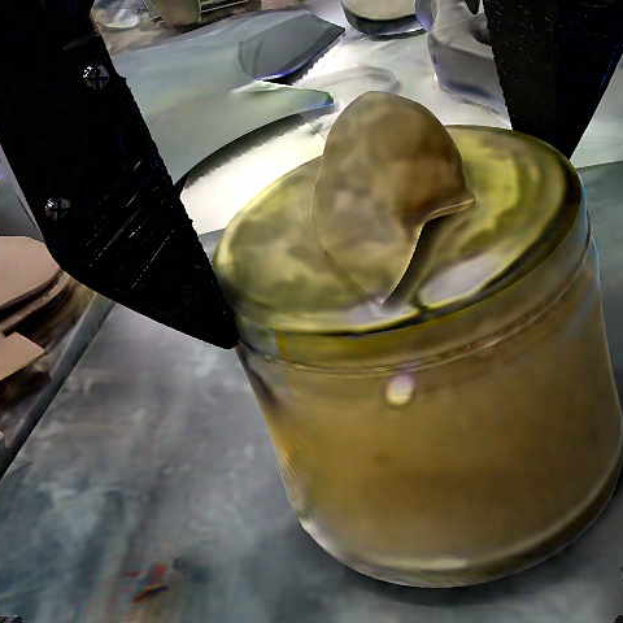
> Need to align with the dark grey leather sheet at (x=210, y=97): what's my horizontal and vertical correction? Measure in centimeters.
Adjust 2.7 centimeters left and 7.9 centimeters up.
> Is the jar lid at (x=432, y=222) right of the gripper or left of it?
Going by the photo, right.
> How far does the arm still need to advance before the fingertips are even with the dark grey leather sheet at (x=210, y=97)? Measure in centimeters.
That'd be 41.7 centimeters.
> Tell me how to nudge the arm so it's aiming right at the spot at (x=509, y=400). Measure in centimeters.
Adjust 4.2 centimeters right and 2.5 centimeters up.
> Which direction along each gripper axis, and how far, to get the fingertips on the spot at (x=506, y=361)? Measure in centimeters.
4.0 centimeters right, 3.4 centimeters up and 2.6 centimeters forward.
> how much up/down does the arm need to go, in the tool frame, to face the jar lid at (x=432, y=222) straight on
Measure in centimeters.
Jog 5.8 centimeters up.
